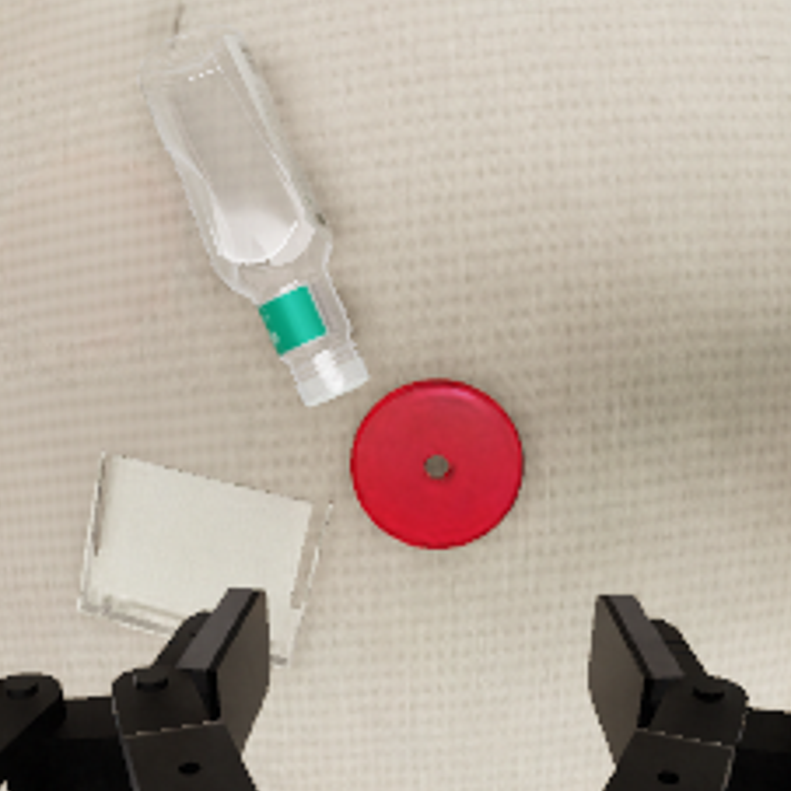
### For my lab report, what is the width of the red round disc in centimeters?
9.6

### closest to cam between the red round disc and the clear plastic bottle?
clear plastic bottle

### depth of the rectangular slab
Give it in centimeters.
46.6

